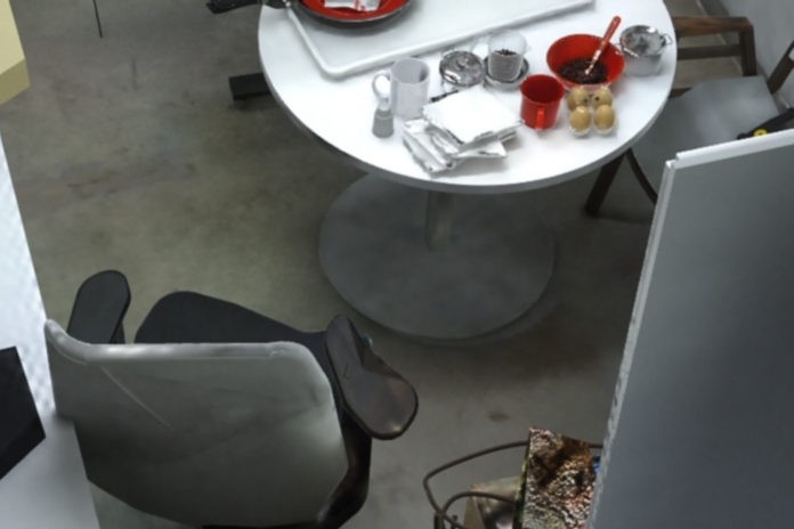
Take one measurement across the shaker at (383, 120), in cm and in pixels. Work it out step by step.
Real size ≈ 7.7 cm
Opposite edges: (383, 101), (383, 137)
Size in pixels = 137 − 101 = 36 px
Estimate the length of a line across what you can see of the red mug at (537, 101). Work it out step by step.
Real size ≈ 7.9 cm
Opposite edges: (521, 101), (559, 102)
Size in pixels = √((559 − 521)² + (102 − 101)²) = 38 px
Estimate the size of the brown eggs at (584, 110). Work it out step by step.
Real size ≈ 10.3 cm
Opposite edges: (566, 115), (614, 104)
Size in pixels = √((614 − 566)² + (115 − 104)²) = 49 px
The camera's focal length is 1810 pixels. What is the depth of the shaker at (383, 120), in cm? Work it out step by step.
Depth = focal length × real size ÷ size in pixels = 1810 × 7.7 ÷ 36 = 387.1 cm
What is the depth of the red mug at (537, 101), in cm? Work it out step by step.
Depth = focal length × real size ÷ size in pixels = 1810 × 7.9 ÷ 38 = 376.3 cm
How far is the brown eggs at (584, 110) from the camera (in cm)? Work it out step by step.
Depth = focal length × real size ÷ size in pixels = 1810 × 10.3 ÷ 49 = 380.5 cm
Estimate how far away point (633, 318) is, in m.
2.256
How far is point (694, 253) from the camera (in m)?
2.159
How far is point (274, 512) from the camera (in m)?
3.351
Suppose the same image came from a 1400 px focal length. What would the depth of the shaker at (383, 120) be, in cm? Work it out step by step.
Depth = focal length × real size ÷ size in pixels = 1400 × 7.7 ÷ 36 = 299.4 cm
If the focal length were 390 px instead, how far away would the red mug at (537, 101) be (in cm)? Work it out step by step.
Depth = focal length × real size ÷ size in pixels = 390 × 7.9 ÷ 38 = 81.1 cm
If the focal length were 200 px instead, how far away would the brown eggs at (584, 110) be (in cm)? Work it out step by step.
Depth = focal length × real size ÷ size in pixels = 200 × 10.3 ÷ 49 = 42.0 cm
